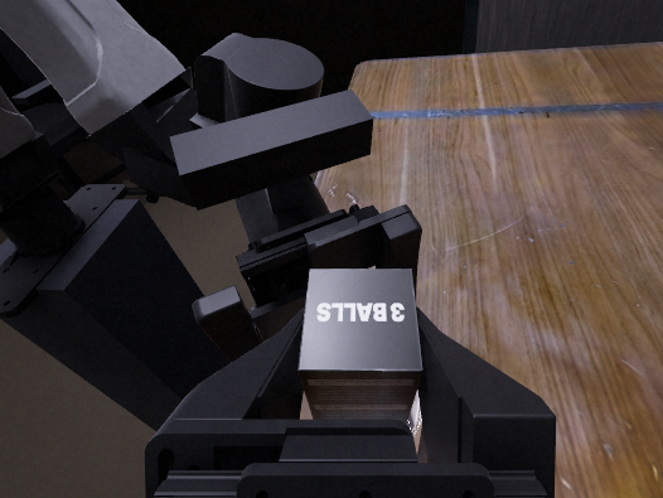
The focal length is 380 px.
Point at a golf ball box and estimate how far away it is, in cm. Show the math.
Pixel: (378, 375)
Edge pixels: (301, 340), (420, 347)
Apparent span = sqrt((420 - 301)^2 + (347 - 340)^2) = 119 px
Real span: about 4.3 cm
Distance = focal length * real span / apparent span = 380 * 4.3 / 119 = 13.7 cm
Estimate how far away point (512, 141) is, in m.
0.489
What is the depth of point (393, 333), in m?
0.140
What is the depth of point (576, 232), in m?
0.366
